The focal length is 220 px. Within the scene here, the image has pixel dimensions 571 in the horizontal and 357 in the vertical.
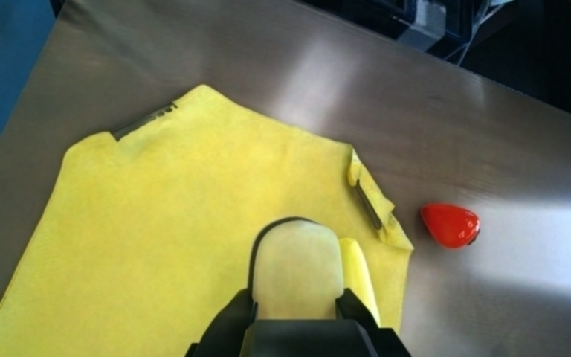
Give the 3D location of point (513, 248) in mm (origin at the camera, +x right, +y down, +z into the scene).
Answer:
(261, 80, 251)

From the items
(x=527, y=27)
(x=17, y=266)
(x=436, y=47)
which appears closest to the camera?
(x=17, y=266)

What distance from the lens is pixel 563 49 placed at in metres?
0.35

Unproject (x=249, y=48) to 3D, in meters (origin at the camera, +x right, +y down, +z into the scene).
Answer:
(-0.034, -0.123, 0.207)

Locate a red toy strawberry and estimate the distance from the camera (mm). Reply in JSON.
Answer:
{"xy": [438, 219], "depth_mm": 204}

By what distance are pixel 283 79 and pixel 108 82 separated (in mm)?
145

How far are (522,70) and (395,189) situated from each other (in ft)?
1.12

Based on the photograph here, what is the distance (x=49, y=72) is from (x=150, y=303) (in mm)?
189

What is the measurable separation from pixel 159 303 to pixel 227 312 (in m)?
0.11

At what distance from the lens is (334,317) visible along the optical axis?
100 millimetres

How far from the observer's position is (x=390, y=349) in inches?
2.73

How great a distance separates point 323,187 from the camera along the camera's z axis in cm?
20.4

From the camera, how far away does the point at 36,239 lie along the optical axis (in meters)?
0.15

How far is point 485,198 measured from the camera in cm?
25.2

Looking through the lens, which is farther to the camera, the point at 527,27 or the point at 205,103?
the point at 527,27

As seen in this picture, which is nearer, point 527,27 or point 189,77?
point 189,77

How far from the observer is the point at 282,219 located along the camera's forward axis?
0.12 metres

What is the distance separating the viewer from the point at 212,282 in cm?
17.0
